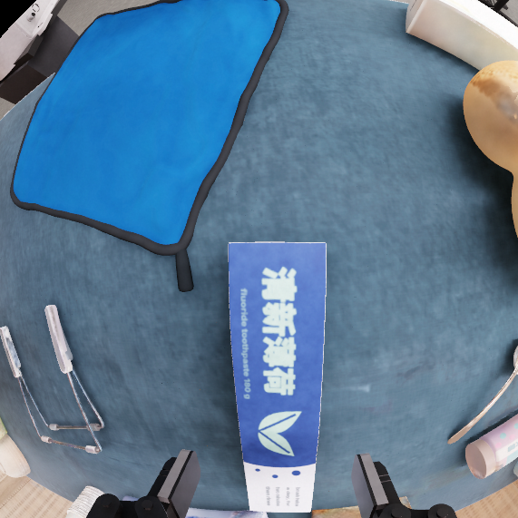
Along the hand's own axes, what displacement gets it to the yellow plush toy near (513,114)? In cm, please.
right by 16.0, up by 21.1, forward by 0.8
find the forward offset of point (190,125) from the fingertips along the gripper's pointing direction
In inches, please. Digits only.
3.2
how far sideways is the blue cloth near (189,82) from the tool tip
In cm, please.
left by 7.8
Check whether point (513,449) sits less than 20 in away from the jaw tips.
Yep.
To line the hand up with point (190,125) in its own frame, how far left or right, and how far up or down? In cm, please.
left by 7.2, up by 21.6
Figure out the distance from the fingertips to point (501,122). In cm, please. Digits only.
26.1
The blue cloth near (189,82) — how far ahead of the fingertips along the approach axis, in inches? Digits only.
3.0
